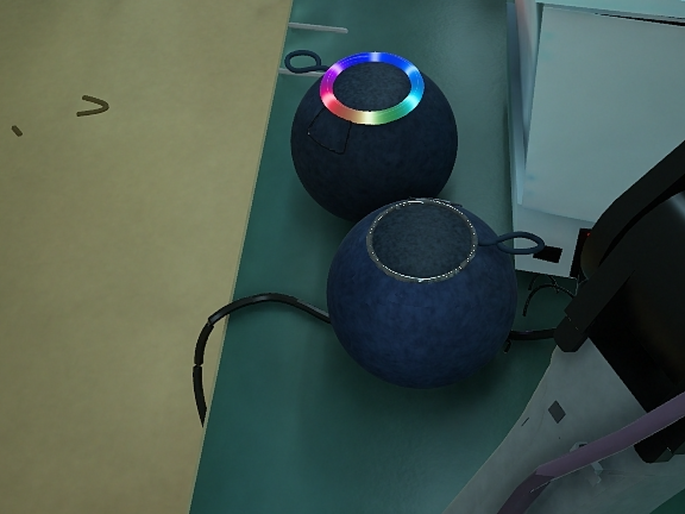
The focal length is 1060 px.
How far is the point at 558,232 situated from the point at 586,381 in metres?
0.374

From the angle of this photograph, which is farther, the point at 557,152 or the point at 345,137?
the point at 345,137

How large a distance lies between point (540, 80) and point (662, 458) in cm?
33.8

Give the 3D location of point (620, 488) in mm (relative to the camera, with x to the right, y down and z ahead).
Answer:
(98, 81, 377)

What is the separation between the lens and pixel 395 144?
30.44 inches

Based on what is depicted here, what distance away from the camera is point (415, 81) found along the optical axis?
0.789 metres

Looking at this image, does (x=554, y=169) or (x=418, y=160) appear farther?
(x=418, y=160)

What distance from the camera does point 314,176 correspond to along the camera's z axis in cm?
80.1

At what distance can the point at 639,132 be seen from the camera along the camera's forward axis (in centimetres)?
65.3

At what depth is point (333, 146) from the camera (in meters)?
0.780

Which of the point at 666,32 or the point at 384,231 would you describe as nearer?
the point at 666,32

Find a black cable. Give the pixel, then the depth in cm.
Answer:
(198, 390), 81.1 cm

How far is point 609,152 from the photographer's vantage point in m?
0.672

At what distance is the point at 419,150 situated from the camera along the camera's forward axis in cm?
78.1

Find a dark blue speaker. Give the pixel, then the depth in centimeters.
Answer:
(382, 156), 77.4 centimeters

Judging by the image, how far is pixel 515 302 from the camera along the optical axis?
2.339 ft

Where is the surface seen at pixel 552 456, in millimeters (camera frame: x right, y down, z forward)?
(78, 74, 395)

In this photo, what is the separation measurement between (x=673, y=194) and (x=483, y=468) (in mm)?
133

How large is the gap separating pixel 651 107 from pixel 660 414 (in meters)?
0.337
